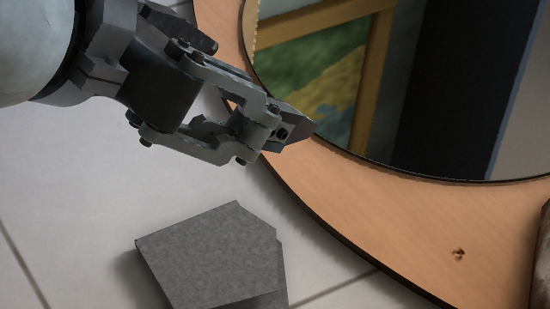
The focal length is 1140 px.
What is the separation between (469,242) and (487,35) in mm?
224

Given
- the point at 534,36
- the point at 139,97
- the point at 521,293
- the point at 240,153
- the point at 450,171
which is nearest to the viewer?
the point at 139,97

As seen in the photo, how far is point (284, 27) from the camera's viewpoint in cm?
91.3

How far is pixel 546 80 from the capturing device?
0.896 meters

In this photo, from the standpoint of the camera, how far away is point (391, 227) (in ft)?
2.552

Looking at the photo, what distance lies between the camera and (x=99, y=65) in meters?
0.411

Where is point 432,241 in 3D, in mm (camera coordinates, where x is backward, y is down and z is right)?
(-772, 59, 106)

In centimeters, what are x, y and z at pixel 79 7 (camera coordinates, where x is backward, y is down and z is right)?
(-41.1, -5.3, -7.0)

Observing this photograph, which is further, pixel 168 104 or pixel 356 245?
pixel 356 245

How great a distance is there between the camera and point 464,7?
0.953 meters

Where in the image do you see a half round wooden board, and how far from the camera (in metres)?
(461, 235), 0.778 metres

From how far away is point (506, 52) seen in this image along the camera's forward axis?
915 mm

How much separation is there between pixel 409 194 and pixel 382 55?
14.5 centimetres

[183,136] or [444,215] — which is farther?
[444,215]

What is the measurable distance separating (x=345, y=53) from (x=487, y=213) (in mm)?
183

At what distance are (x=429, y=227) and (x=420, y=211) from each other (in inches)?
0.57

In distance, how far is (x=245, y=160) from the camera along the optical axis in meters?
0.470

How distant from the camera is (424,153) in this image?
0.826 meters
